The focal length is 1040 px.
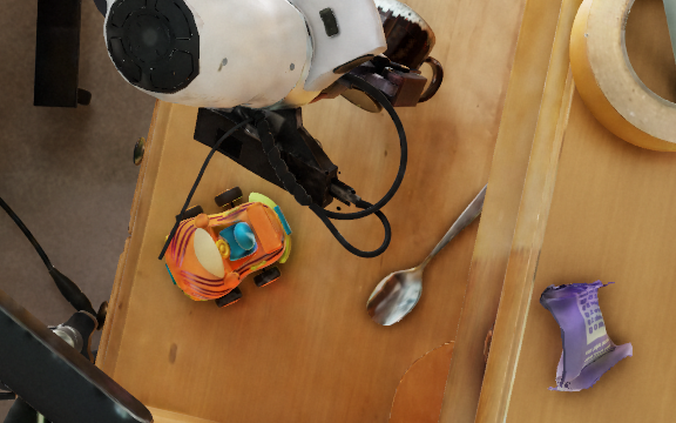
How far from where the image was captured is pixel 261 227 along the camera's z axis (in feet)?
3.194

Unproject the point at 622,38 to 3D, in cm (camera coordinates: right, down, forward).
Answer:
(15.4, -9.3, 56.1)

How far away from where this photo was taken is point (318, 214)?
787 millimetres

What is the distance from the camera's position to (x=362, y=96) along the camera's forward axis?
945mm

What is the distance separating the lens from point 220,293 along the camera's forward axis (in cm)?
98.8

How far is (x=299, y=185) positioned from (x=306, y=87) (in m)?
0.075

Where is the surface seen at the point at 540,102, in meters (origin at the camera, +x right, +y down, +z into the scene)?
(0.128, -0.068, 0.655)

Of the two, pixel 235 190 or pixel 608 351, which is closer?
pixel 608 351

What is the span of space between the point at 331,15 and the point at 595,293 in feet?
0.986

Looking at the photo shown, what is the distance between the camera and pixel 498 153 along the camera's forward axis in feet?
2.176

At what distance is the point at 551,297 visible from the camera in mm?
584

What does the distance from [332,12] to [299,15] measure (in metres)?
0.024

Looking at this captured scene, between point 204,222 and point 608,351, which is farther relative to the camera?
point 204,222

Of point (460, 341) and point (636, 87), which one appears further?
point (460, 341)

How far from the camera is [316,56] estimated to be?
0.766 meters

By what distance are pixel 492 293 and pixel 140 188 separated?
52.4cm

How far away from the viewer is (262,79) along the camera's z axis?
718 millimetres
